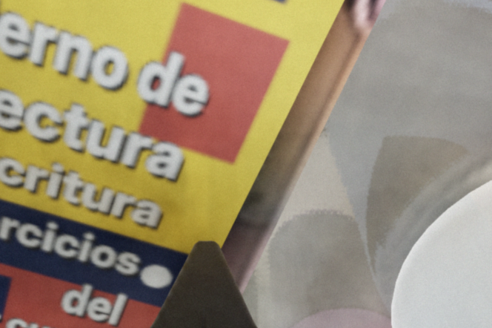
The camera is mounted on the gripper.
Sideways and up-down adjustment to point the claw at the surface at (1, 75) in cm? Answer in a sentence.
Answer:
The move is 4.1 cm left and 4.0 cm up.
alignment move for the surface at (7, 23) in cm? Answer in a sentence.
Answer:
Shift it 3.8 cm left and 5.0 cm up.
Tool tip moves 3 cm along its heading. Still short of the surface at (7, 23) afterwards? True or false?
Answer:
false
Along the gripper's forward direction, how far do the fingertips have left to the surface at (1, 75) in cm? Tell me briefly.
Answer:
Approximately 1.1 cm.
